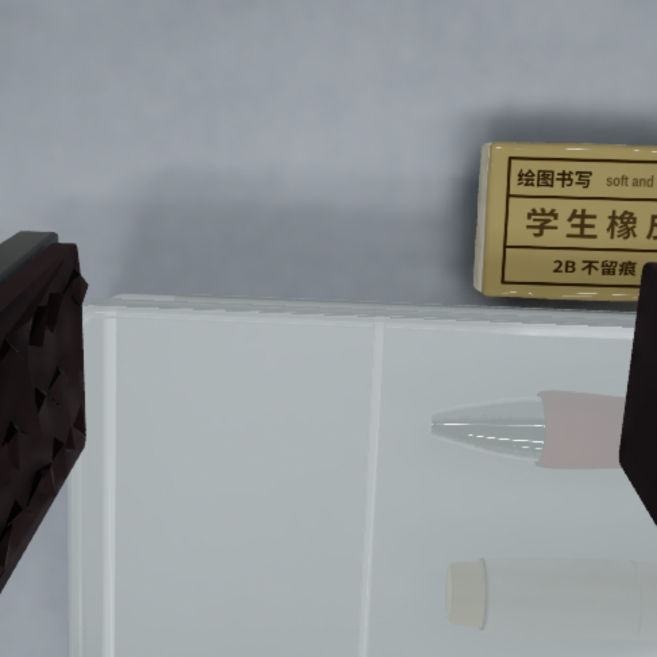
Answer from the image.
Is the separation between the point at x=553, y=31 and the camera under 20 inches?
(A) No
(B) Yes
(B) Yes

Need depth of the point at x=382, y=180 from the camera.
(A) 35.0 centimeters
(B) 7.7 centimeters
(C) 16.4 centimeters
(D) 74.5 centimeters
(C) 16.4 centimeters

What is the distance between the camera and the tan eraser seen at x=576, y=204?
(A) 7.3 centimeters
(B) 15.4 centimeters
(B) 15.4 centimeters

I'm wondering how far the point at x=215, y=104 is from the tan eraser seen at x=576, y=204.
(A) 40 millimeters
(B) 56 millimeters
(B) 56 millimeters

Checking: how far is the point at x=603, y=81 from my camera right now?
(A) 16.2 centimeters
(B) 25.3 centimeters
(A) 16.2 centimeters

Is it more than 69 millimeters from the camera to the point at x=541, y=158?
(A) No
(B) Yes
(B) Yes

